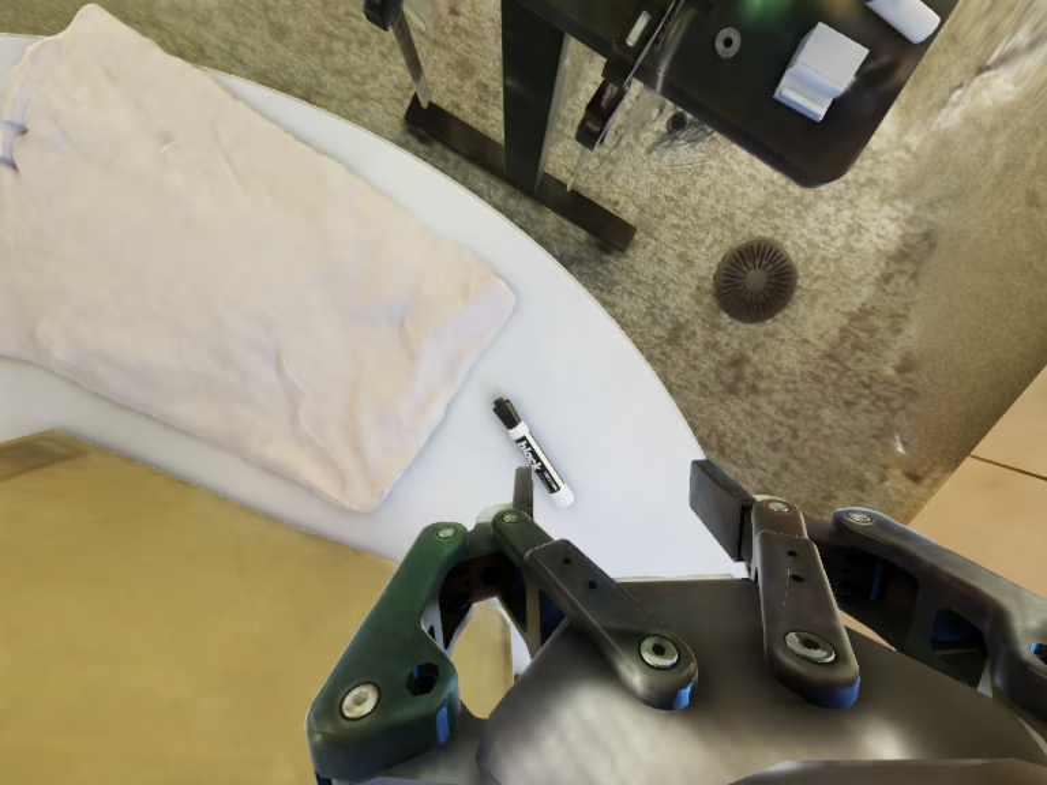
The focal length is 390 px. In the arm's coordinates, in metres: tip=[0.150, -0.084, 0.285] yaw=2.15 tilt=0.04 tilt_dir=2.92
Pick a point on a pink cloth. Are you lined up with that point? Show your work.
Pink cloth: at (296, 262)
Spot straight below the gripper: (557, 389)
Gap right in the image ≈ -0.220 m
Gap up in the image ≈ 0.121 m
Image right, in the arm's axes = (cos(yaw), sin(yaw)) = (cos(2.15), sin(2.15)) = (-0.547, 0.837)
Image up, in the arm's axes = (-sin(yaw), cos(yaw)) = (-0.837, -0.547)
Move = gap right × image right + gap up × image up = -0.220 × (-0.547, 0.837) + 0.121 × (-0.837, -0.547) = (0.019, -0.250) m
New position = tip + move = (0.150, -0.084) + (0.019, -0.250) = (0.169, -0.334) m
Length of the move = √(0.019² + (-0.250)²) = 0.251 m
Lined up (within 0.02 m)? 0.251 ≥ 0.02, so no
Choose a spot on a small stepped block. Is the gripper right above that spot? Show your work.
Small stepped block: at (803, 87)
Spot straight below the gripper: (557, 389)
Gap right in the image ≈ 0.191 m
Gap up in the image ≈ 0.231 m
Image right, in the arm's axes = (cos(yaw), sin(yaw)) = (cos(2.15), sin(2.15)) = (-0.547, 0.837)
Image up, in the arm's axes = (-sin(yaw), cos(yaw)) = (-0.837, -0.547)
Move = gap right × image right + gap up × image up = 0.191 × (-0.547, 0.837) + 0.231 × (-0.837, -0.547) = (-0.298, 0.034) m
New position = tip + move = (0.150, -0.084) + (-0.298, 0.034) = (-0.148, -0.050) m
Length of the move = √((-0.298)² + 0.034²) = 0.300 m
Lined up (within 0.02 m)? 0.300 ≥ 0.02, so no
